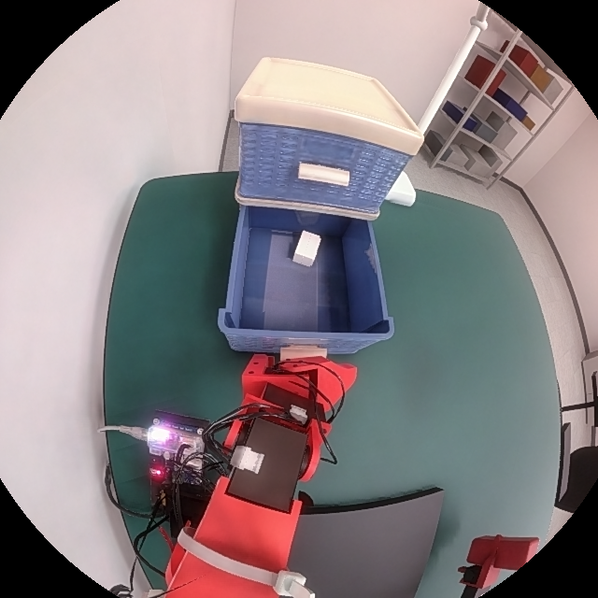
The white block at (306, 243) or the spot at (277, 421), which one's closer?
spot at (277, 421)
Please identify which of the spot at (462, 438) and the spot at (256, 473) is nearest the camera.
spot at (256, 473)
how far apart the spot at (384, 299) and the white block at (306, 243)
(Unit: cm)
10.5
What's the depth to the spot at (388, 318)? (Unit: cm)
16.8
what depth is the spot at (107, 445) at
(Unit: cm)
15.1
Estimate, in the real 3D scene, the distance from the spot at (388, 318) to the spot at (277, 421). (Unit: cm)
11.1
